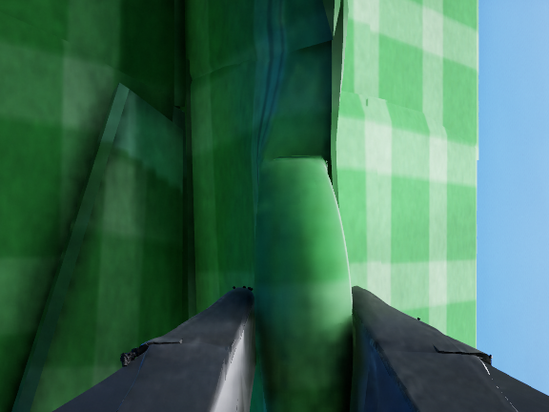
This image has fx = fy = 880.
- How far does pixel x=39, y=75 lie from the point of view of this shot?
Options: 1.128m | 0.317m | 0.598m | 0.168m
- 0.168m
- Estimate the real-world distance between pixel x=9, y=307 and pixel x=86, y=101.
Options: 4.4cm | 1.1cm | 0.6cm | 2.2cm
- 4.4cm
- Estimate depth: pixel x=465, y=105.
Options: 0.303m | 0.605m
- 0.303m
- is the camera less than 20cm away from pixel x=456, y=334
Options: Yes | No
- No
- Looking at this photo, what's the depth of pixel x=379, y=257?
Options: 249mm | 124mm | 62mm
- 249mm
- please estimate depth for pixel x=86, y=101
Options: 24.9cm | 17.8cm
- 17.8cm
